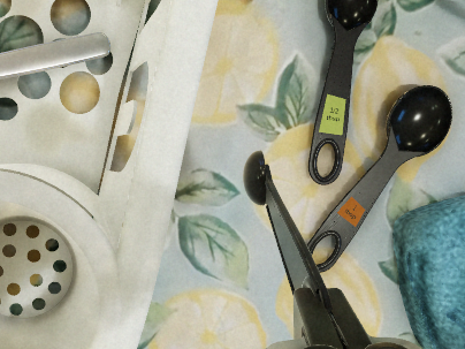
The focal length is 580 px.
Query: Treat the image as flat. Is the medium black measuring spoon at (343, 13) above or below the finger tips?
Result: above
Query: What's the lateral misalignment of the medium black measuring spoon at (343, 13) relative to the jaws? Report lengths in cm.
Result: 5.7 to the right
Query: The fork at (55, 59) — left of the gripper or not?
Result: yep
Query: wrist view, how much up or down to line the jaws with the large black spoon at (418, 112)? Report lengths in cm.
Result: 3.4 up
